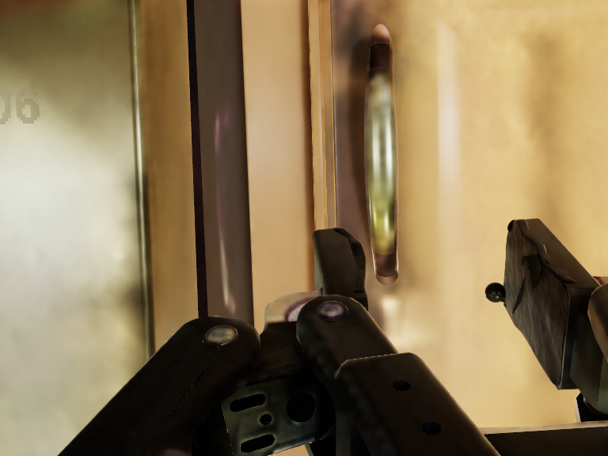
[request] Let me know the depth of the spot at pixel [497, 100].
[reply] 25.1 cm
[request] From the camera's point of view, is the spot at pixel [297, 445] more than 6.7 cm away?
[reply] yes
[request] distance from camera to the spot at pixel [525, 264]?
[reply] 15.3 cm
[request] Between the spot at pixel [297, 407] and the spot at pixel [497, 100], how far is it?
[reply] 16.6 cm
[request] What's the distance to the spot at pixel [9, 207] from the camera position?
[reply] 20.2 cm
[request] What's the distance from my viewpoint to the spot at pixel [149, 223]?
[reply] 19.9 cm
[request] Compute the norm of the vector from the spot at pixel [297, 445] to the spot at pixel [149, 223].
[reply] 9.6 cm
